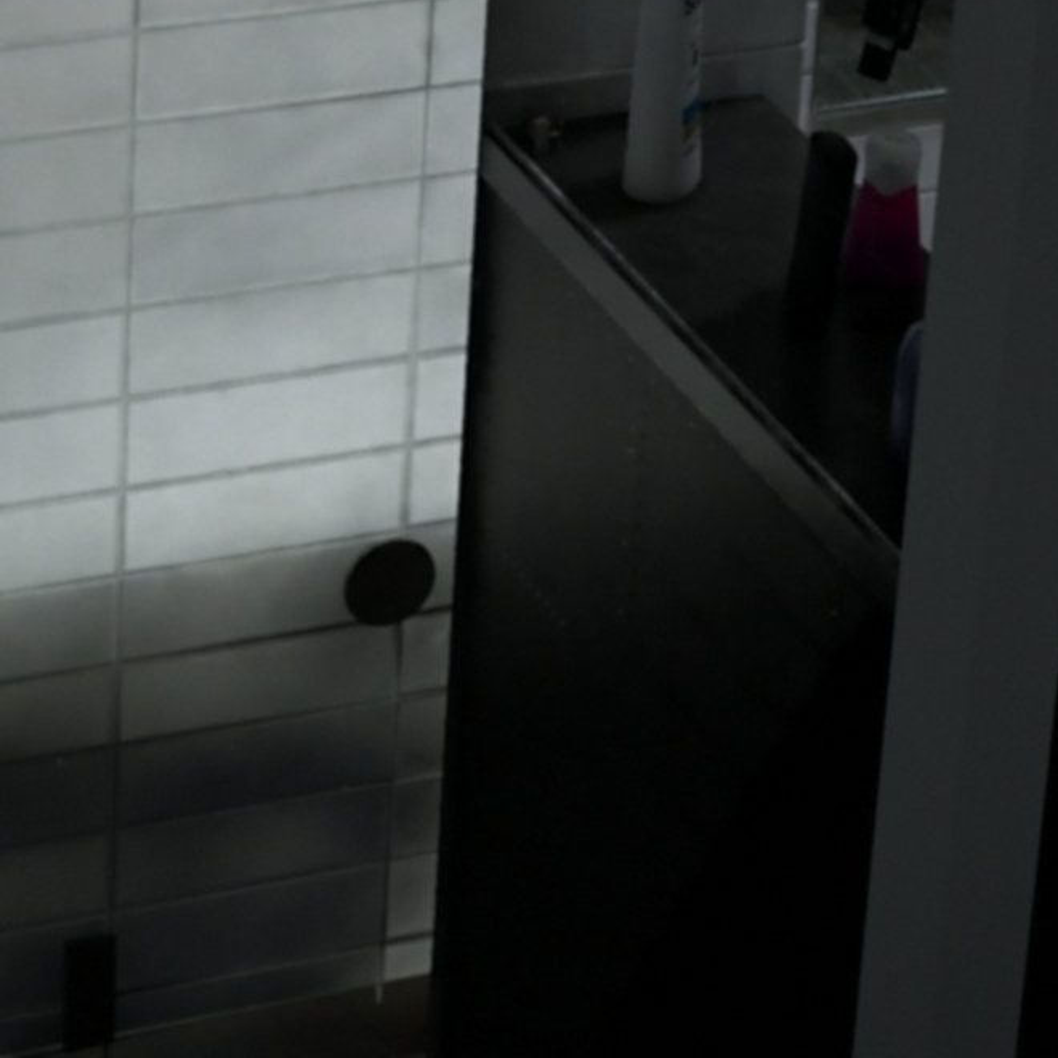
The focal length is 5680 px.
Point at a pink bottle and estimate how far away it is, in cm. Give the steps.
Position in the image: (901, 218)
Endpoints: (881, 285), (883, 128)
Size in the image = √((883 - 881)² + (285 - 128)²) = 157 px
Real size ≈ 10.7 cm
Distance from the camera = focal length × real size / size in the image = 5680 × 10.7 / 157 = 387.1 cm
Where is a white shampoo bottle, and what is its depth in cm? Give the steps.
Position in the image: (670, 60)
Endpoints: (636, 41), (700, 48)
Size in the image = √((700 - 636)² + (48 - 41)²) = 64 px
Real size ≈ 4.6 cm
Distance from the camera = focal length × real size / size in the image = 5680 × 4.6 / 64 = 408.2 cm
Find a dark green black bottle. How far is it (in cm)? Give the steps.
Position in the image: (821, 183)
Endpoints: (803, 337), (836, 131)
Size in the image = √((836 - 803)² + (337 - 131)²) = 209 px
Real size ≈ 14.0 cm
Distance from the camera = focal length × real size / size in the image = 5680 × 14.0 / 209 = 380.5 cm
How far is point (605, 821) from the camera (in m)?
3.991
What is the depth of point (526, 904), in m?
4.149
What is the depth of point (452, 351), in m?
4.267
